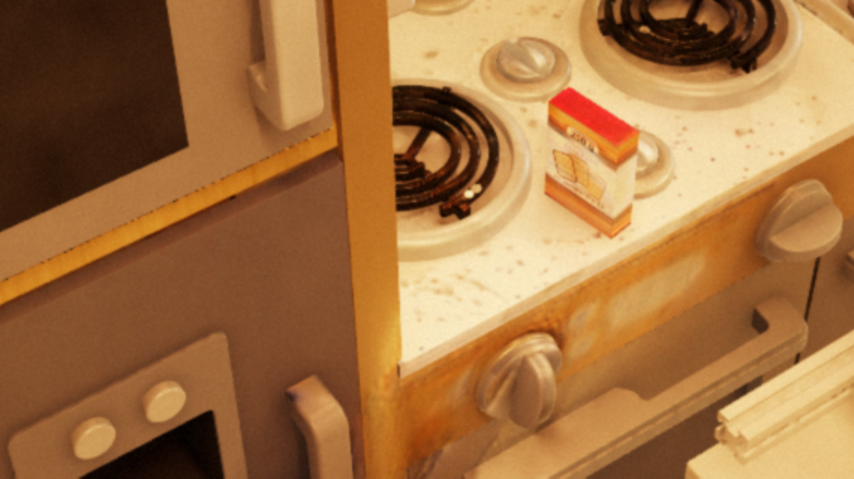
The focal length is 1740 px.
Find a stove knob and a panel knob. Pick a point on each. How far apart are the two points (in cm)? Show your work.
Stove knob: pixel (516, 65), depth ≈ 102.0 cm
Panel knob: pixel (517, 392), depth ≈ 93.9 cm
Difference in the image plane ≈ 17.9 cm
Depth difference = 102.0 - 93.9 = 8.1 cm
Distance = √(difference in the image plane² + depth difference²) = √(17.9² + 8.1²) = 19.6 cm
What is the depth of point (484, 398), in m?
0.930
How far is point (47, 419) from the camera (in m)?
0.745
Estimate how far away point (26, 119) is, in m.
0.642
